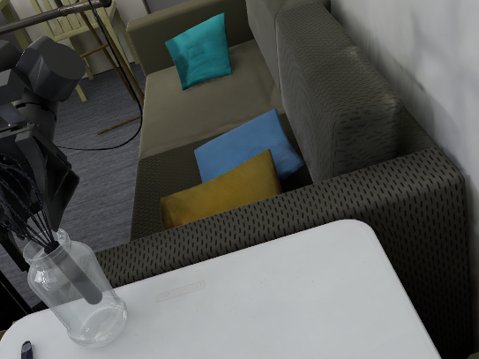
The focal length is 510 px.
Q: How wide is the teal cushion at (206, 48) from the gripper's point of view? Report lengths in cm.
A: 22.3 cm
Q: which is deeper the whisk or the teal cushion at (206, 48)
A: the teal cushion
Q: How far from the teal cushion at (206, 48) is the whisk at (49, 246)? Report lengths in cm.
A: 145.6 cm
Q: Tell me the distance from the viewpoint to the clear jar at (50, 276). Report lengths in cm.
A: 64.5 cm
